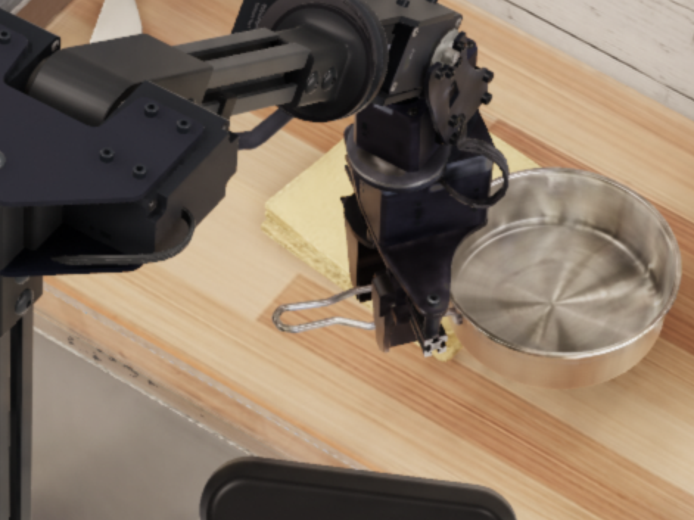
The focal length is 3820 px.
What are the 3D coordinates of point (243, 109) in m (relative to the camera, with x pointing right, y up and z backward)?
(-0.035, 0.051, -1.288)

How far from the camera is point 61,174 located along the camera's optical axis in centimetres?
115.4

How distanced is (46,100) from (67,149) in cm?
3.2

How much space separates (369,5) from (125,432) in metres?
0.383

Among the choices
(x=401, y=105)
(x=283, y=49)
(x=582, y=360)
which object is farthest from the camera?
(x=582, y=360)

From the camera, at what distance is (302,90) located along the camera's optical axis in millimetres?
1321

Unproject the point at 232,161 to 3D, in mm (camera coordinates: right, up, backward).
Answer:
(-36, 31, -1187)

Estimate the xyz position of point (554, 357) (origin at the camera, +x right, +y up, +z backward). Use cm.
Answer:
(8.3, -3.9, -153.3)

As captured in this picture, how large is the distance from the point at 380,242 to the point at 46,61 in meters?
0.328

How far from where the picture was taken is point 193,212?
117.8cm

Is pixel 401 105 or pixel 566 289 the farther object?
pixel 566 289

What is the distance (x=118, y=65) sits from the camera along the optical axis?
120.1 cm

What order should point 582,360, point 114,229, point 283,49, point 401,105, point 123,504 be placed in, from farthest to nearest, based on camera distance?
1. point 123,504
2. point 582,360
3. point 401,105
4. point 283,49
5. point 114,229

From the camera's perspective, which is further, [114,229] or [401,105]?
[401,105]

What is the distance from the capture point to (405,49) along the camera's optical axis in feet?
4.550

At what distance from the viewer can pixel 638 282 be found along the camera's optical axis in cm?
159.6

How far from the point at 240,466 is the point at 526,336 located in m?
0.477

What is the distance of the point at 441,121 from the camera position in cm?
144.2

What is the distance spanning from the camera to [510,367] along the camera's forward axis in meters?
1.552

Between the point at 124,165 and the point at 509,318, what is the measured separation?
0.447 m

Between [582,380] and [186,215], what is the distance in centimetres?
41.6

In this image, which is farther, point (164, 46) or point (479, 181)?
point (479, 181)

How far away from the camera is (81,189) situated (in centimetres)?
115.1
